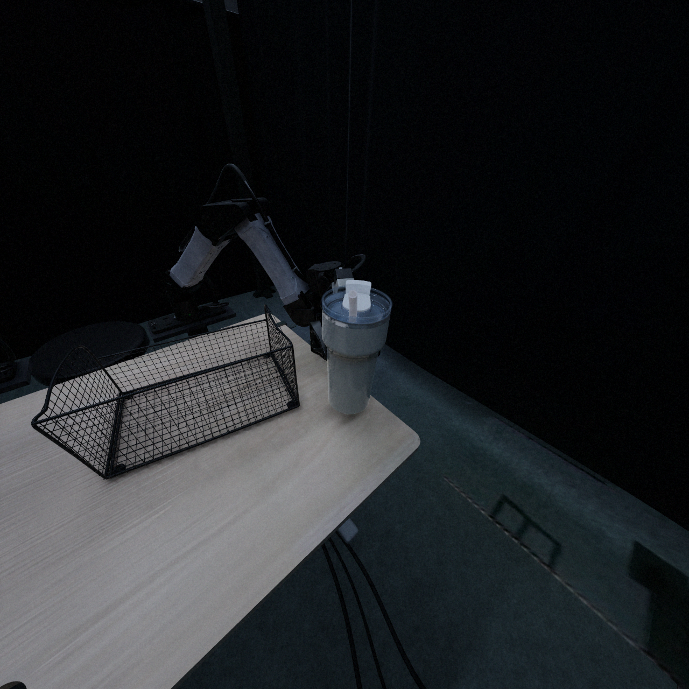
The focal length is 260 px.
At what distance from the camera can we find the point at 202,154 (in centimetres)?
163.8

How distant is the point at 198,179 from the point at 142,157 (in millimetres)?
289

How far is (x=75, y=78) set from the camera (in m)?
1.219

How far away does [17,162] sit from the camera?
47.48 inches

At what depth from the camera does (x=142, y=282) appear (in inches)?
68.58

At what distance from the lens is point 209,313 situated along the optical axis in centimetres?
77.6

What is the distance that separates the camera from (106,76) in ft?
4.139

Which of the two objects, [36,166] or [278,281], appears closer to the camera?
[278,281]

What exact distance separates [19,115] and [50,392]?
1725mm

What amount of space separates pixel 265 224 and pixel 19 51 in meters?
1.682

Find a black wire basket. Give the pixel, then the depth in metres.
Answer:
[120, 469], 0.414 metres

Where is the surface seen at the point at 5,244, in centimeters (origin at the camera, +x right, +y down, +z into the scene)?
(-169.8, -50.2, 128.9)

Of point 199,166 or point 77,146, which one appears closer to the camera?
point 77,146

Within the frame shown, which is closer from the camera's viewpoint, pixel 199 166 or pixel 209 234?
pixel 209 234

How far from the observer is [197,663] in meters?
0.266

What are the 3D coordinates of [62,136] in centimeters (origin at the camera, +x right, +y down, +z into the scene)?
(-137.4, -101.2, 125.6)

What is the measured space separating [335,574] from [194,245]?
0.983 m

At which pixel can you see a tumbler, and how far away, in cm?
(354,371), 39.1 cm

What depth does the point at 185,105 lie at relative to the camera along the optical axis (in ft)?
4.861
